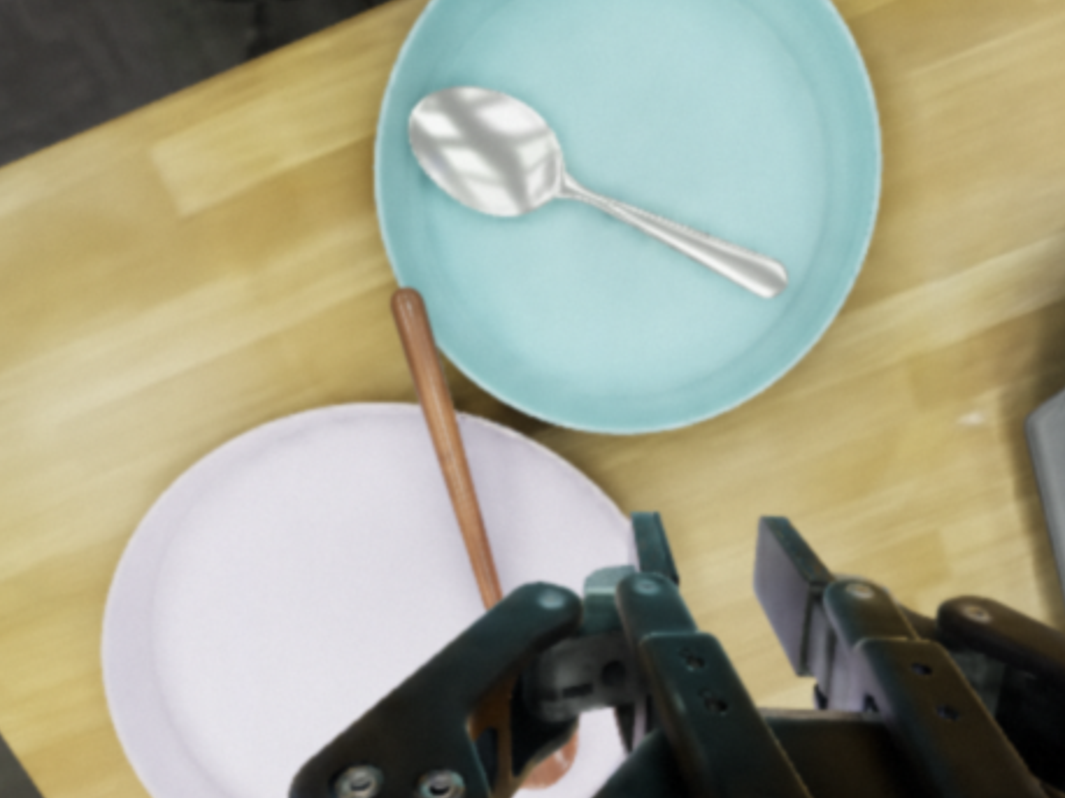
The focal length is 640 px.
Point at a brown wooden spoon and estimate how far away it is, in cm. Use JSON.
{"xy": [440, 403], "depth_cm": 23.7}
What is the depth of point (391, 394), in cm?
26.9
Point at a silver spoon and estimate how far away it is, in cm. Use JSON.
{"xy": [519, 150], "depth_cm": 24.6}
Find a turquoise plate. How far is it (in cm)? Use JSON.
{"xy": [566, 298], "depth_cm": 25.9}
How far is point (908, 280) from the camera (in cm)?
26.4
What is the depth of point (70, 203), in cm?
25.0
